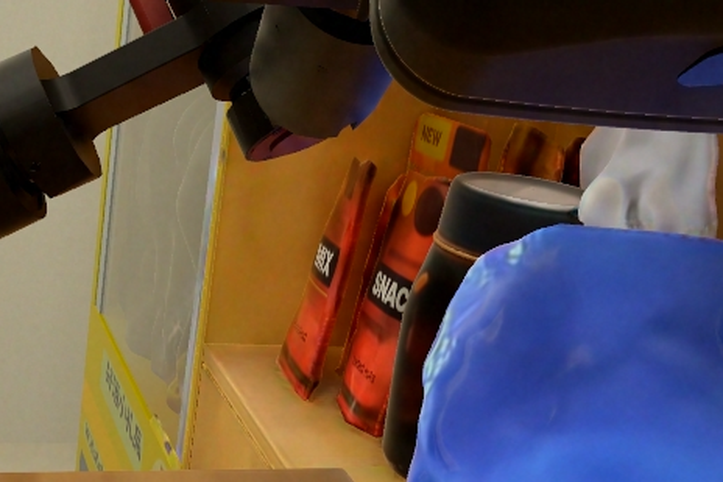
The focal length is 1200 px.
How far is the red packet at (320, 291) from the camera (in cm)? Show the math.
Real span ≈ 18.8 cm
Edge pixels: (293, 389), (357, 159)
Span in the image = sqrt((357 - 293)^2 + (389 - 159)^2) = 239 px
Distance from the camera = focal length * real span / span in the image = 1200 * 18.8 / 239 = 94.4 cm
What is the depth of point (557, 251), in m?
0.56
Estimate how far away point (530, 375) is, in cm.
52.7
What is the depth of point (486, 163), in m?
0.96
